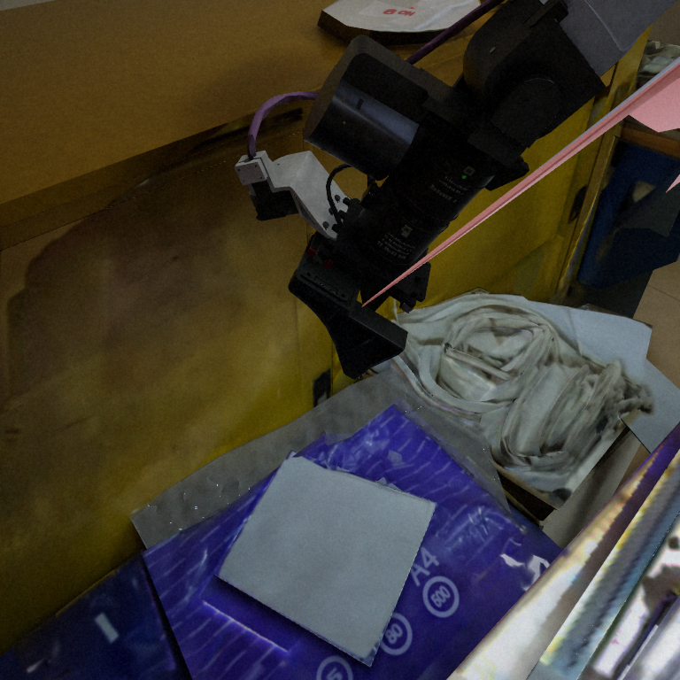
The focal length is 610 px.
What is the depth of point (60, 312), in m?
0.54
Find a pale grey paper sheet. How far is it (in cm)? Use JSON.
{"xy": [317, 571], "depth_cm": 67.3}
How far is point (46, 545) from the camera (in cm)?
66.8
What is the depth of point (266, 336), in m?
0.77
